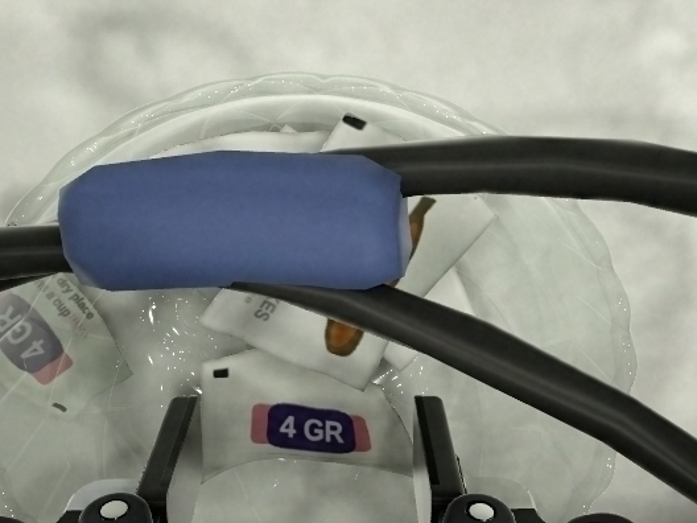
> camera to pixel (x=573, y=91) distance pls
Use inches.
7.3 in
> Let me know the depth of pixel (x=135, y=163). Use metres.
0.069 m
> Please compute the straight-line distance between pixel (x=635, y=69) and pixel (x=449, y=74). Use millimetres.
43 mm
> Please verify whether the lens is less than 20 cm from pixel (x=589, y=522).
Yes
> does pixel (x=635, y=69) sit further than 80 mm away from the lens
Yes
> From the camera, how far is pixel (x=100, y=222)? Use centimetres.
6.7 cm
